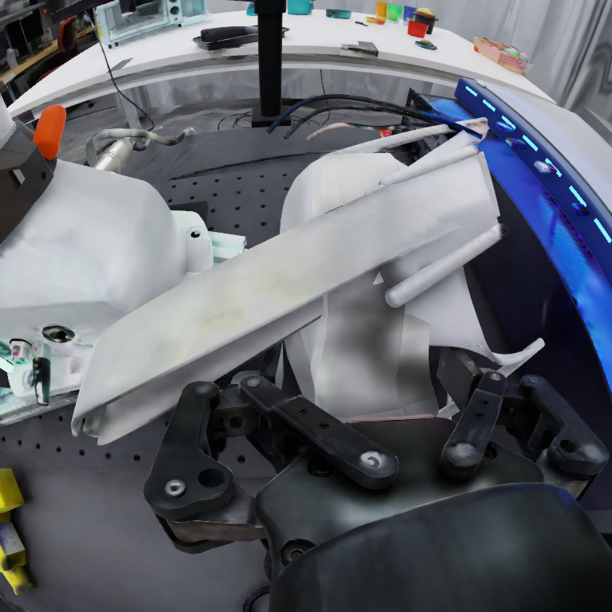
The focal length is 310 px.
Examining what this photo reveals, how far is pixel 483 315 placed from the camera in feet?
0.846

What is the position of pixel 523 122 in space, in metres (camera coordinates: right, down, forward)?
(0.233, -0.197, 0.234)

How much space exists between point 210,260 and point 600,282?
0.314m

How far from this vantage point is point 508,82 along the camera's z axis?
60.2 centimetres

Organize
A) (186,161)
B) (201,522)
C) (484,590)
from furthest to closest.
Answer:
(186,161), (201,522), (484,590)

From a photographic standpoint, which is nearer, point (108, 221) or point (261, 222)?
point (108, 221)

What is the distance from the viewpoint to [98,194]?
14.8cm

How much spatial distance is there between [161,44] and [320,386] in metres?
1.101

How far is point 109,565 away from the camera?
0.460 ft

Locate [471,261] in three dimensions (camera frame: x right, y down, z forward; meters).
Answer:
(0.169, -0.045, 0.285)

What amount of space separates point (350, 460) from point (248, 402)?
5.1cm

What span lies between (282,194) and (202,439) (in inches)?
10.71

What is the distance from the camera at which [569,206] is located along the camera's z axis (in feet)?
0.654

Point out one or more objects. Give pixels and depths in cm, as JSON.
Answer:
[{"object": "laptop", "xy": [552, 139], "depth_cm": 22.6}, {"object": "toy basket", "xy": [480, 45], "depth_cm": 75.5}, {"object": "white headset", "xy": [384, 264], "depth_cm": 13.8}, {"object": "black tray", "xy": [220, 44], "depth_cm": 53.0}]

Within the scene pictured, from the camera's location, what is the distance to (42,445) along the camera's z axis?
17.0 cm

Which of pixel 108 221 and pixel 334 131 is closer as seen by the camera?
pixel 108 221

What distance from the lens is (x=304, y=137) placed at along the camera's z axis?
0.388 meters

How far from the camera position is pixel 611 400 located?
0.127m
